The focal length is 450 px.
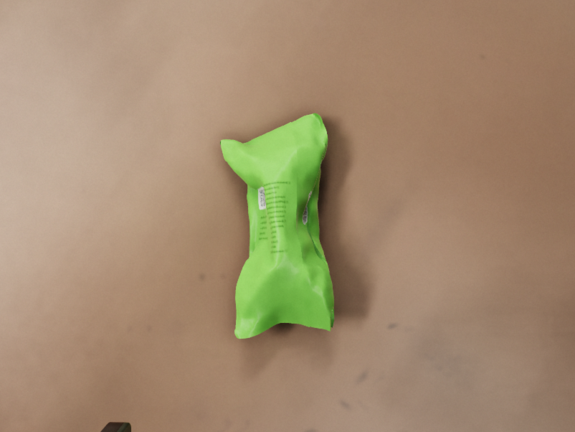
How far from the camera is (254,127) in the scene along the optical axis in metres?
0.28

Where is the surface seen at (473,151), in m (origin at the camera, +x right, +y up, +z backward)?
(0.117, 0.041, -0.284)

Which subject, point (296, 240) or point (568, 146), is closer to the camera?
point (296, 240)

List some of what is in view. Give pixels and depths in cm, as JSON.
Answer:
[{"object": "green snack bag", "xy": [290, 198], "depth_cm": 24.8}]

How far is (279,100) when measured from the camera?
0.28m

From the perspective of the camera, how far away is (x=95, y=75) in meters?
0.28

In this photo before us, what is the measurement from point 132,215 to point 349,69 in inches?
6.53

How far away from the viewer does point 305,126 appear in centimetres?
26.9

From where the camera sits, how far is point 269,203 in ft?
0.81

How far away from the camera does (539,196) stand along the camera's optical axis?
0.28m

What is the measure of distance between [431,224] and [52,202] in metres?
0.24

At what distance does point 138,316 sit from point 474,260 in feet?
0.70

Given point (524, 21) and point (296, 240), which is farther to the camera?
point (524, 21)

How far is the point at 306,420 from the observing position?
0.943 ft

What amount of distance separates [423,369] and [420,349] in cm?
1.3

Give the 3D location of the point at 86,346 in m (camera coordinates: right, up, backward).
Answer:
(-0.127, -0.082, -0.286)

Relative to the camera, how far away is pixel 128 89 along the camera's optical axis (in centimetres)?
28.4
